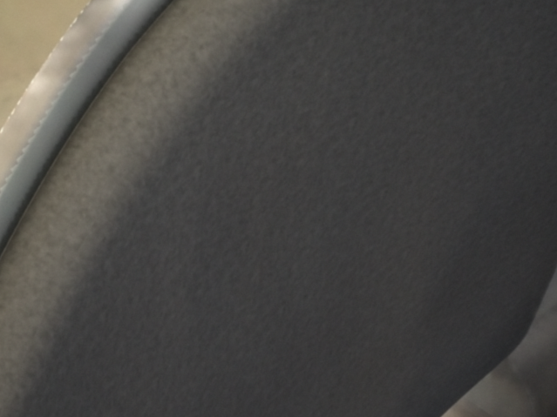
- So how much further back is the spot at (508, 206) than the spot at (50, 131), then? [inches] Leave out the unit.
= 10.9
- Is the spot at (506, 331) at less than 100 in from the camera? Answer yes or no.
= Yes
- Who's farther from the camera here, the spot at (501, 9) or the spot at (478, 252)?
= spot at (478, 252)
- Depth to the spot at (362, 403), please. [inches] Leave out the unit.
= 47.3
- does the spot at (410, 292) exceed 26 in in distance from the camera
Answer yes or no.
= Yes
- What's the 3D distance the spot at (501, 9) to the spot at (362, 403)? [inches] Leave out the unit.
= 9.7
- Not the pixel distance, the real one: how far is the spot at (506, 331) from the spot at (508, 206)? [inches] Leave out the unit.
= 6.2
